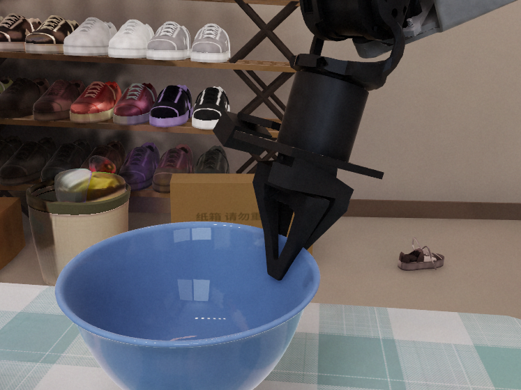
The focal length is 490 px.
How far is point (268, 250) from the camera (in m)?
0.381
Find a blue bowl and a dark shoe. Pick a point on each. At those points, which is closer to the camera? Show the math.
Blue bowl: at (198, 342), depth ≈ 25.2 cm
Dark shoe: at (32, 164), depth ≈ 159.4 cm
Comparison: 25.2 < 159.4
Closer: blue bowl
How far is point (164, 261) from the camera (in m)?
0.397
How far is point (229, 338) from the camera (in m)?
0.257
